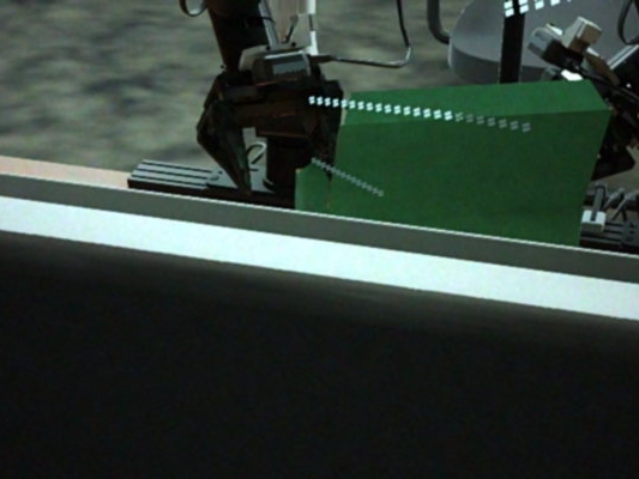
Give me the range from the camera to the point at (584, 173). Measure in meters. About 1.48 metres.
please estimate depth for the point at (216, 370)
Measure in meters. About 1.05 metres.
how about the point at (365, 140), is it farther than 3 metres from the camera No.
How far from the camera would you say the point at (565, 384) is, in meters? About 0.99 metres.
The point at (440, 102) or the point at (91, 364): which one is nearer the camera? The point at (91, 364).
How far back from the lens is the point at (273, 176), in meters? About 1.97 metres.
